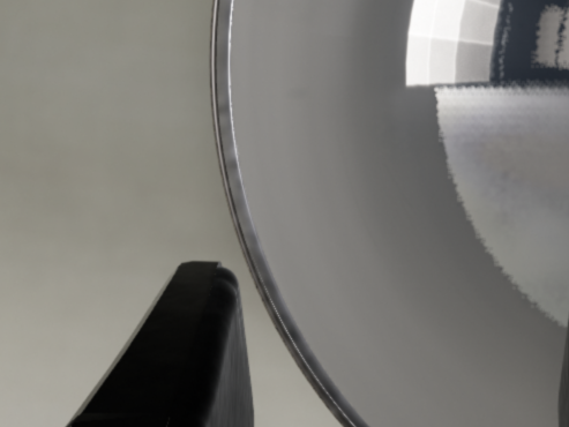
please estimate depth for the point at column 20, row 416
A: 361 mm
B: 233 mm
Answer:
B
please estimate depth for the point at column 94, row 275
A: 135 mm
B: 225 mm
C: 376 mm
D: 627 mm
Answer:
B
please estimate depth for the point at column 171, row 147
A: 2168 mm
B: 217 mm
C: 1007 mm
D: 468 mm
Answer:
B
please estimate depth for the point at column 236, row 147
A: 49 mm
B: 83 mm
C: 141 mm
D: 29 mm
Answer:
C
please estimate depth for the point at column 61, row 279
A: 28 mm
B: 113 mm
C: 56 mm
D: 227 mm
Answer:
D
